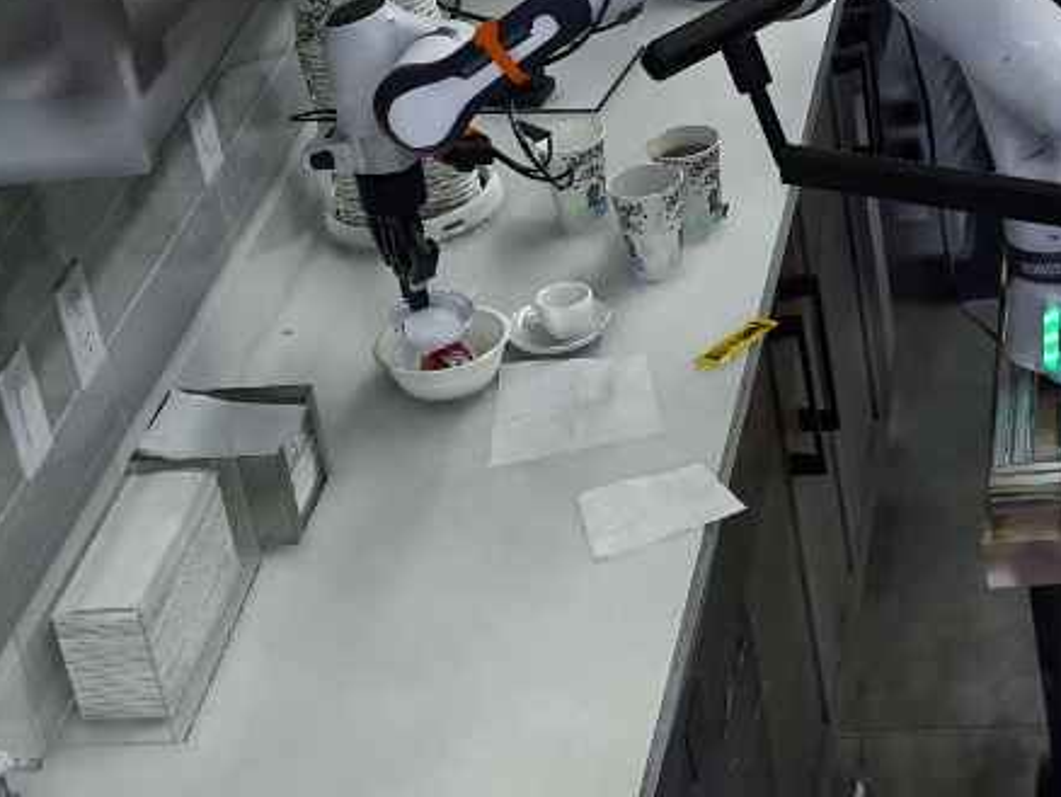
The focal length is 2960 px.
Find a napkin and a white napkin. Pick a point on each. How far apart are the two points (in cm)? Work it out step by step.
Napkin: pixel (667, 507), depth ≈ 298.6 cm
White napkin: pixel (529, 396), depth ≈ 323.7 cm
Gap in the image plane ≈ 17.5 cm
Depth gap = 323.7 − 298.6 = 25.1 cm
Distance = √(gap in the image plane² + depth gap²) = √(17.5² + 25.1²) = 30.6 cm
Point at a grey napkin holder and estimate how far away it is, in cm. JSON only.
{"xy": [274, 485], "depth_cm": 301.7}
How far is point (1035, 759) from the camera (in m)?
3.892
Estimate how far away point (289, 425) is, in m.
3.091
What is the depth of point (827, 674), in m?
3.770
